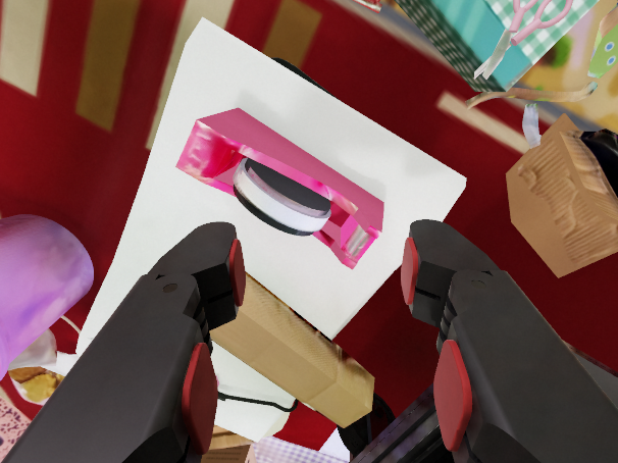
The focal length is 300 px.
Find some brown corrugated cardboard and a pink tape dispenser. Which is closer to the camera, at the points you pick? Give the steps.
Brown corrugated cardboard: pixel (591, 236), depth: about 53.8 cm
Pink tape dispenser: pixel (213, 150), depth: about 22.9 cm
Compare the depths: 22.9 < 53.8
Closer: pink tape dispenser
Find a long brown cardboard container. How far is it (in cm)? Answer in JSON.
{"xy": [304, 348], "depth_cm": 36.2}
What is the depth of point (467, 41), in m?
0.350
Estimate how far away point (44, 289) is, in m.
0.511
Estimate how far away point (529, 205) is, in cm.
52.5
